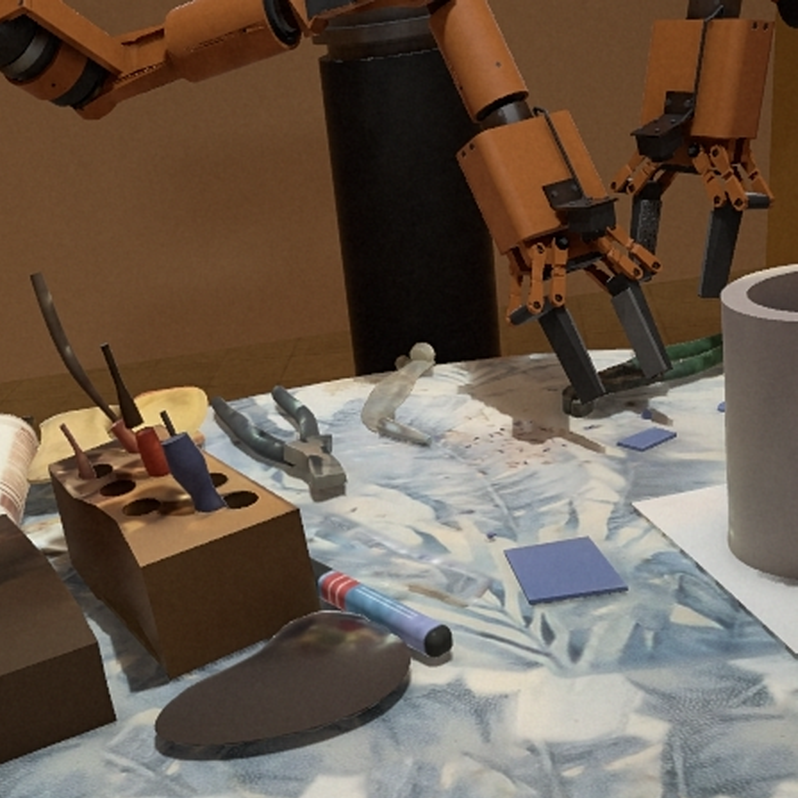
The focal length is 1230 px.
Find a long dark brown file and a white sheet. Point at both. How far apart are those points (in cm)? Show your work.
Long dark brown file: pixel (54, 324), depth ≈ 76.4 cm
White sheet: pixel (702, 531), depth ≈ 73.1 cm
Offset across the image ≈ 40.8 cm
Depth offset = 76.4 - 73.1 = 3.3 cm
Total distance = sqrt(offset across the image^2 + depth offset^2) = sqrt(40.8^2 + 3.3^2) = 40.9 cm
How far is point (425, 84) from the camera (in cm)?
115.0
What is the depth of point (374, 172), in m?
1.191
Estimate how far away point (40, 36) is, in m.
0.949
